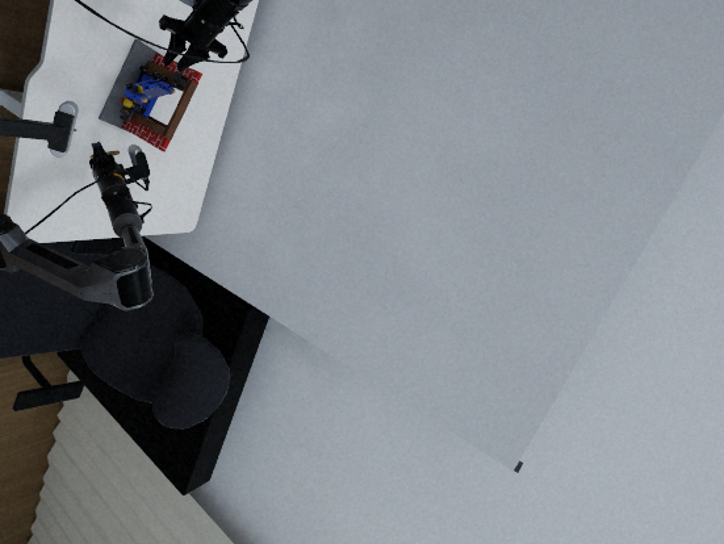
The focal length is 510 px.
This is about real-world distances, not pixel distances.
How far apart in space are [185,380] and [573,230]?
3.960ft

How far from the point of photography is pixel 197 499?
2.158m

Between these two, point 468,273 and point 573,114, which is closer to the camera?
point 573,114

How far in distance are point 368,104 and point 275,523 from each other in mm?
1539

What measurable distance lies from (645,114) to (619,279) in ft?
1.069

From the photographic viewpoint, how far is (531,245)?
118.0 centimetres

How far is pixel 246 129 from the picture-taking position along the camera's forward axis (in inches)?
60.78

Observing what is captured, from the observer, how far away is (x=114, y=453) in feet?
7.525

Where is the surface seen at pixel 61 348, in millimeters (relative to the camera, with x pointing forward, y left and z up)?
(1818, 1117, -286)

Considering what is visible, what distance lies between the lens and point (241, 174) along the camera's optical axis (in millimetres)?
1574

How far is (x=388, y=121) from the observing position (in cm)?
131.0

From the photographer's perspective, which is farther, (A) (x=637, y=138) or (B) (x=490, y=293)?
(B) (x=490, y=293)

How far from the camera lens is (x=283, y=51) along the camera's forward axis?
1445 mm

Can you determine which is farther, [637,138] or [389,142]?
[389,142]

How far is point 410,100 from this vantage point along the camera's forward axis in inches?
50.17

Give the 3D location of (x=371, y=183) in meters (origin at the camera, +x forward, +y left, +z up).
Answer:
(1.354, -0.021, 0.236)

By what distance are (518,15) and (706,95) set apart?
0.395m
